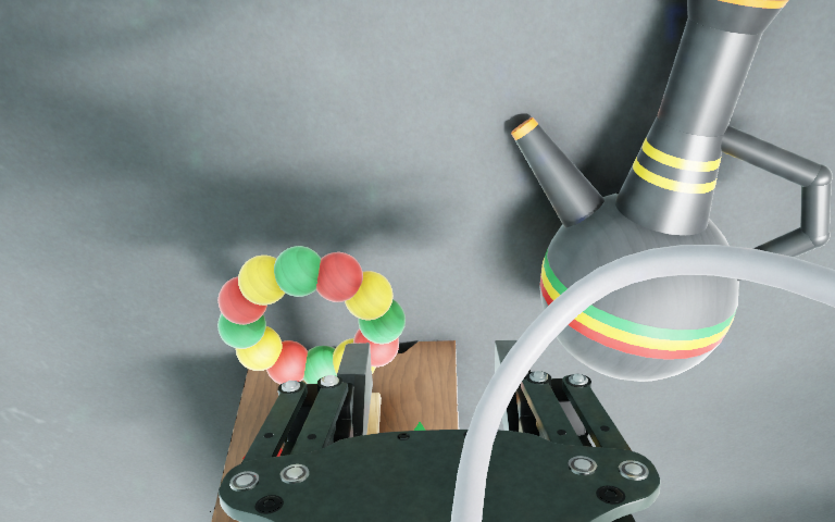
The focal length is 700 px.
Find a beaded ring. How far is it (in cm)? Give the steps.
Pixel: (371, 297)
Endpoints: (220, 314), (404, 314)
Apparent span = 404 - 220 = 184 px
True span ~ 5.9 cm
Distance = focal length * true span / apparent span = 700 * 5.9 / 184 = 22.4 cm
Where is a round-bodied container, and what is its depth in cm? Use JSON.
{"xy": [714, 30], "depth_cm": 19.6}
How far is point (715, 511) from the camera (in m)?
0.438
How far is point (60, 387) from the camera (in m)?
0.360
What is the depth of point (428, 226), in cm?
28.0
